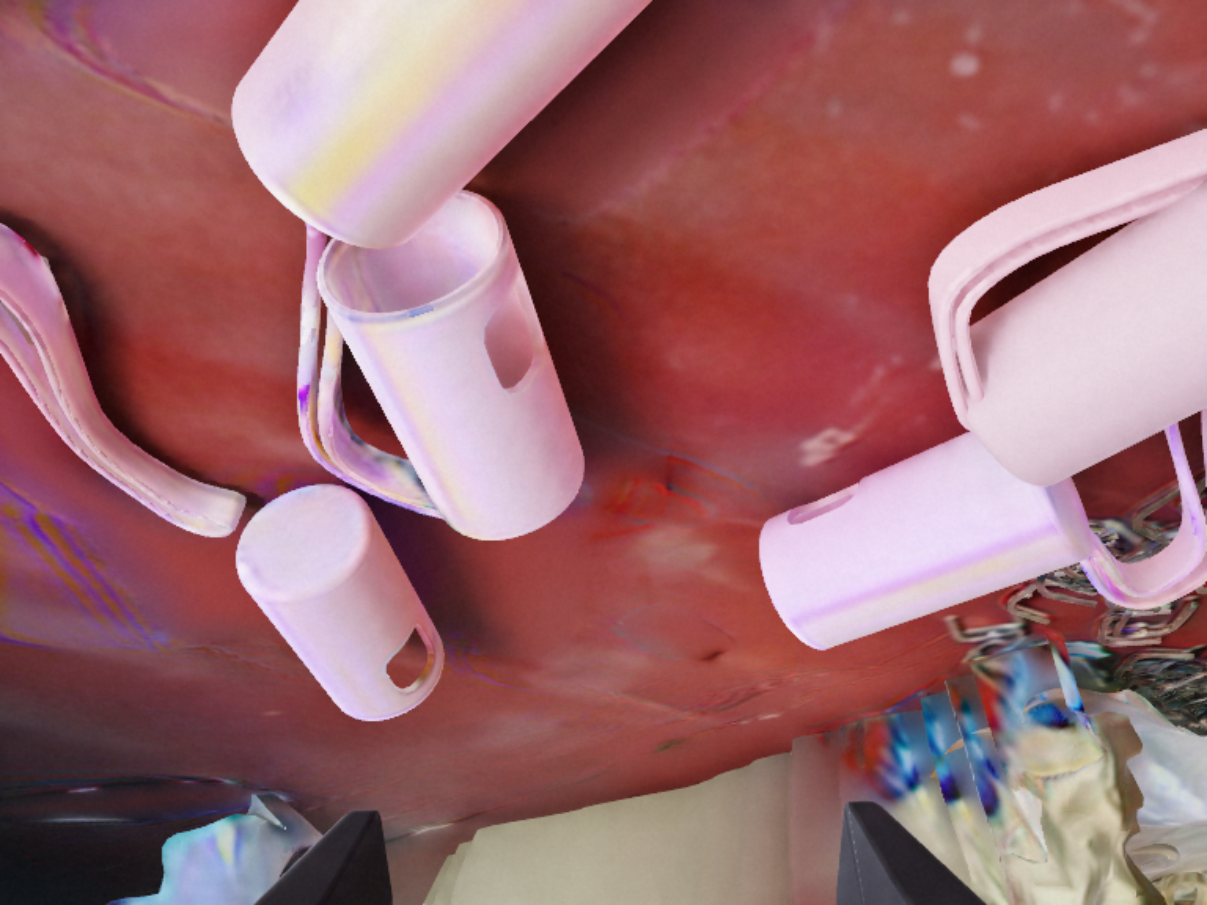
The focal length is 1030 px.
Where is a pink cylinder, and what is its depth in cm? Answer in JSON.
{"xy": [1034, 406], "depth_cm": 16.6}
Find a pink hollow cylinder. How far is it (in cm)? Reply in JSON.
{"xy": [473, 371], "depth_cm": 16.3}
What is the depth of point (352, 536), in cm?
22.3
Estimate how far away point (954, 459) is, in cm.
20.0
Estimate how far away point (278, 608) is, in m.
0.22
